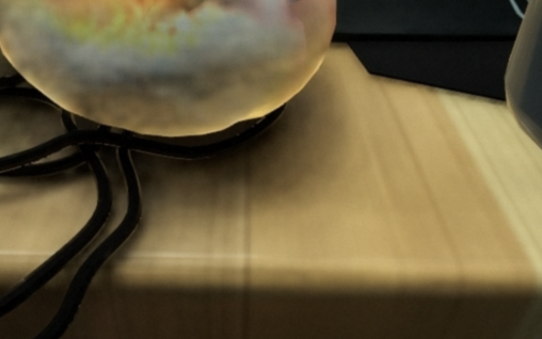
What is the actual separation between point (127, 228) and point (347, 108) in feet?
0.230

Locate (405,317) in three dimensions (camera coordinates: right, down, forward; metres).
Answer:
(0.026, 0.028, 0.103)

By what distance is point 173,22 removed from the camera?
0.086 m

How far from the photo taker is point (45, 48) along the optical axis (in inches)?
3.62

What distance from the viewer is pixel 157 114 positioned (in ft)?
0.311

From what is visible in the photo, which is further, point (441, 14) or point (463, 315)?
point (441, 14)

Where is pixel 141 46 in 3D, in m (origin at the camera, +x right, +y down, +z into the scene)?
(-0.021, -0.020, 0.087)

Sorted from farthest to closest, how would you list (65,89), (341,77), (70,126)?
(341,77)
(70,126)
(65,89)

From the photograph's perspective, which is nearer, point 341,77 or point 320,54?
point 320,54

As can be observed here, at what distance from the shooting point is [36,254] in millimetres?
96

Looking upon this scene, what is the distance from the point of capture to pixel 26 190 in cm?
10.9

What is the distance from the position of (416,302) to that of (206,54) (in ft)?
0.195

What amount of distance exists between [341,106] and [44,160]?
0.249ft

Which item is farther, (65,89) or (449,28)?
(449,28)

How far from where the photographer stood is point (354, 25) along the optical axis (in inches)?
6.75

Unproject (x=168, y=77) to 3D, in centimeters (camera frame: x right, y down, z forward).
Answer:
(-1.8, -1.6, 8.9)

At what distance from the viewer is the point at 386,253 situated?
10.1cm

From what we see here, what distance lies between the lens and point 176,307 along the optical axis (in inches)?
3.92

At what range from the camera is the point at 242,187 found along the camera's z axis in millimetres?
114

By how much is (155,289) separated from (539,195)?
3.28 inches

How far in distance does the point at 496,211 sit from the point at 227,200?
56 millimetres

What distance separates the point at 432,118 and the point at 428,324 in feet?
0.186

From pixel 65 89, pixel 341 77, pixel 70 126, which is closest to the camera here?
pixel 65 89
